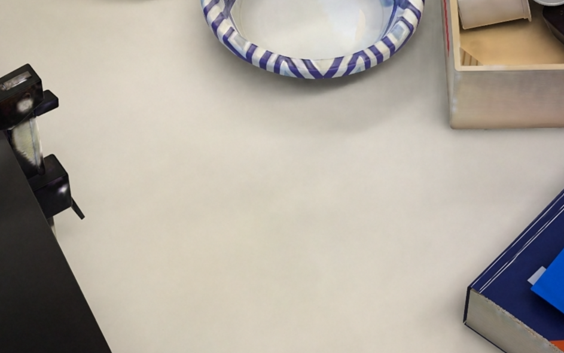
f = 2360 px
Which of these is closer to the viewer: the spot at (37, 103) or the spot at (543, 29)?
the spot at (37, 103)
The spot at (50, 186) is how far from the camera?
1.39 m
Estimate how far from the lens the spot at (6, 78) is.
1.32 m
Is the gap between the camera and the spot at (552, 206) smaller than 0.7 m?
no
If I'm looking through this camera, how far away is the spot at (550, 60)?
1.57 m
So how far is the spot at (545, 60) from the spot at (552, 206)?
0.15 m
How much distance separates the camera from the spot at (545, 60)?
1.57 m
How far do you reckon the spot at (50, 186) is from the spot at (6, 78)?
0.09 m
